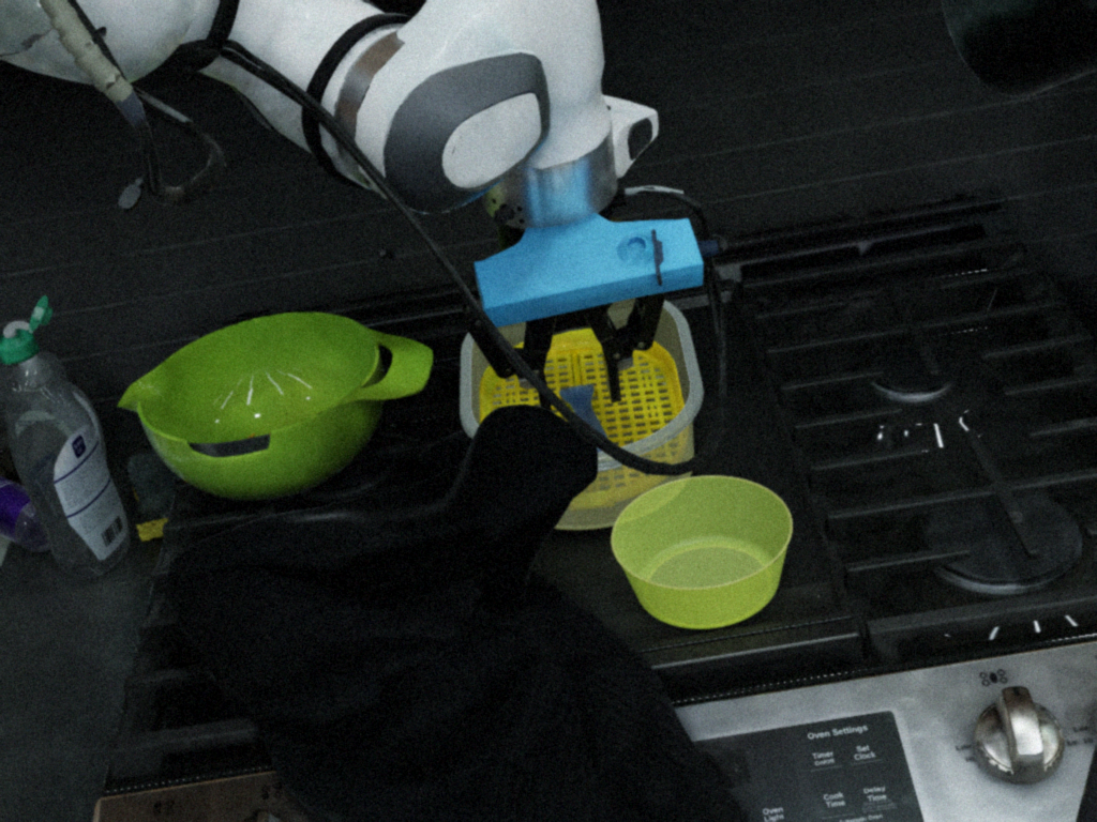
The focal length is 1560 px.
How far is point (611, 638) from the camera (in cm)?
99.5
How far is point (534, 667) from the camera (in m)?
0.945
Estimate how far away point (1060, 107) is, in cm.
139.8
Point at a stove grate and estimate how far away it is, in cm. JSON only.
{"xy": [754, 291], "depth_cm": 136.6}
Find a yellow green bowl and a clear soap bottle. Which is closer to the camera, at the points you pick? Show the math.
Yellow green bowl: pixel (716, 557), depth ≈ 106.3 cm
Clear soap bottle: pixel (60, 426), depth ≈ 126.4 cm
Depths: 106.3 < 126.4
Closer: yellow green bowl
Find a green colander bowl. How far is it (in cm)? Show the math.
Position in the image: (258, 378)
Edges: (173, 472), (371, 329)
Size in pixels = √((371 - 173)² + (472 - 329)²) = 244 px
Physical size ≈ 19.0 cm
Distance = focal length × physical size / size in pixels = 1560 × 19.0 / 244 = 121.5 cm
